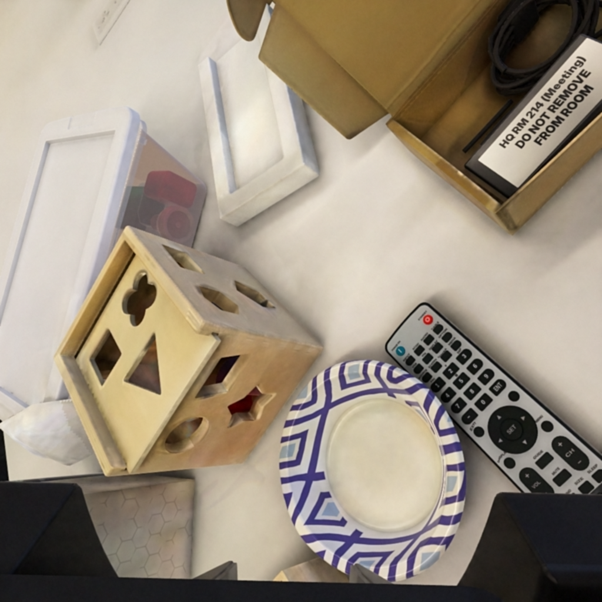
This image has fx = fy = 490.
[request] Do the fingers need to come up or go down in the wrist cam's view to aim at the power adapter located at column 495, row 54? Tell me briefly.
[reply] Go up.
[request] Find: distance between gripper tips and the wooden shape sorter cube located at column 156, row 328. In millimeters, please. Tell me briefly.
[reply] It's 254 millimetres.
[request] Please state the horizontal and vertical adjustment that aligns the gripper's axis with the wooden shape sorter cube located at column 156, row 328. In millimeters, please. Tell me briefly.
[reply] It's 110 millimetres left and 21 millimetres down.
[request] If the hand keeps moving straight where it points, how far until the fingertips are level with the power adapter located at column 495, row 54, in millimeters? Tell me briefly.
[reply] Estimated 281 millimetres.
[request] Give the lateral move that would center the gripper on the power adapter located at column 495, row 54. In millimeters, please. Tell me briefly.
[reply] Around 137 millimetres right.
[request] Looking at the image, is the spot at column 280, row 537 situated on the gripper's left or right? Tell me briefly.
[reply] I'd say left.
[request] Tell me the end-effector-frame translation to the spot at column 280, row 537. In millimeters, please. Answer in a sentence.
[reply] It's 18 millimetres left, 210 millimetres down and 212 millimetres forward in the gripper's frame.
